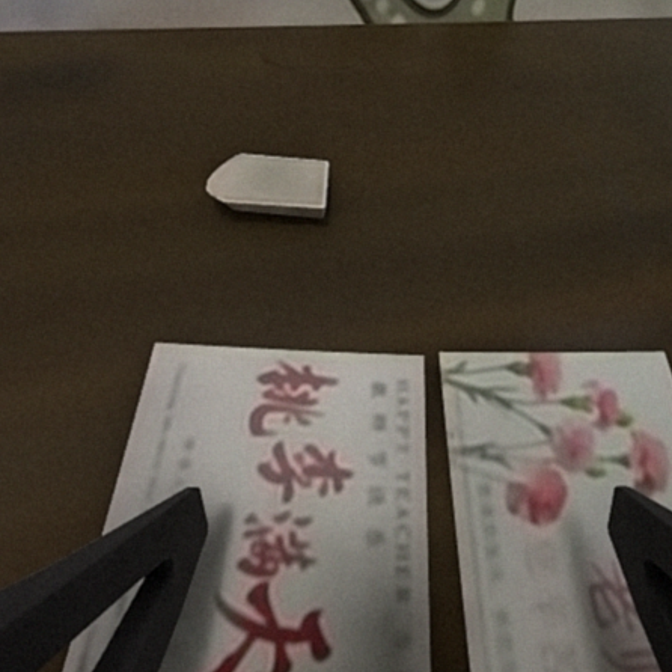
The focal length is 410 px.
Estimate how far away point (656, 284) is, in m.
0.179
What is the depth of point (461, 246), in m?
0.175
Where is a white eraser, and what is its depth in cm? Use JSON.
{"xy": [284, 180], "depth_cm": 16.5}
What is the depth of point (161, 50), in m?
0.206
